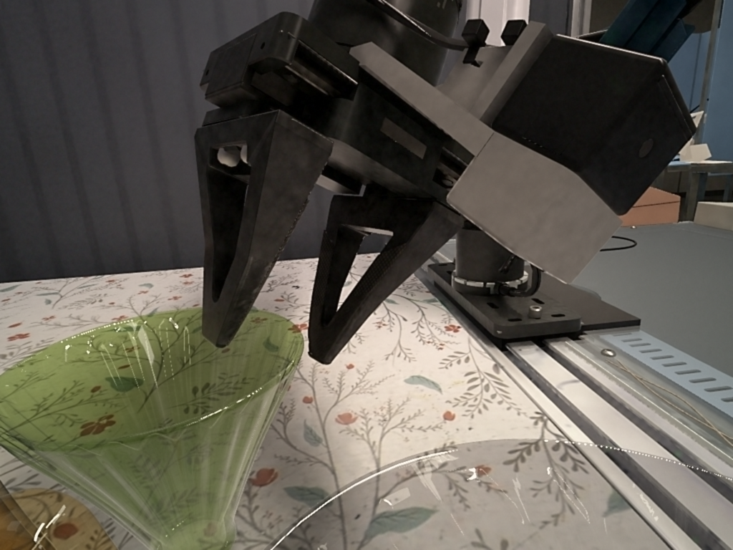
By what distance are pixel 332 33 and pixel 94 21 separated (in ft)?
1.99

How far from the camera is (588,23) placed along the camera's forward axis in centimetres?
66.2

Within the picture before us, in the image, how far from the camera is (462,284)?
40.1 cm

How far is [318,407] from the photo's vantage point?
0.849 feet

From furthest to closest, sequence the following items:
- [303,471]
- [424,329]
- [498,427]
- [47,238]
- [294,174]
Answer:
[47,238], [424,329], [498,427], [303,471], [294,174]

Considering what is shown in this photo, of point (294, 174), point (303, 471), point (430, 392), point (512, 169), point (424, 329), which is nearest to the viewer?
point (512, 169)

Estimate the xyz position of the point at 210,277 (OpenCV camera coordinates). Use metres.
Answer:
(-0.057, 0.001, 0.161)

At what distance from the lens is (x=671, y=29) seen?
94mm

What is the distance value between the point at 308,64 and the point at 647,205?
78.2 centimetres

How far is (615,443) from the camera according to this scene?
0.22 m

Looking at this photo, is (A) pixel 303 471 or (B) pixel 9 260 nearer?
(A) pixel 303 471

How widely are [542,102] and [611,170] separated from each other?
0.069ft

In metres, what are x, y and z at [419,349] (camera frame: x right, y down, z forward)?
(0.040, 0.055, 0.326)

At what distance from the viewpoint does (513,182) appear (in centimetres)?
9.5

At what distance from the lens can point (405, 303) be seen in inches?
16.71

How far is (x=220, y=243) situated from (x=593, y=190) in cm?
12.4

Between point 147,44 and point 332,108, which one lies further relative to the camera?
point 147,44

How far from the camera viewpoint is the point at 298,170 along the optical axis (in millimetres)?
132

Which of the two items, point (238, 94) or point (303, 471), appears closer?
point (238, 94)

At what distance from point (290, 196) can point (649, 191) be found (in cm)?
79.1

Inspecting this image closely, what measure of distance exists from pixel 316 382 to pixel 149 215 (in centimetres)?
49.8

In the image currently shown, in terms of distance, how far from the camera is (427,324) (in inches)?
14.66

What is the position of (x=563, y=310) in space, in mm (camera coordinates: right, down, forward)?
(156, 28, 347)
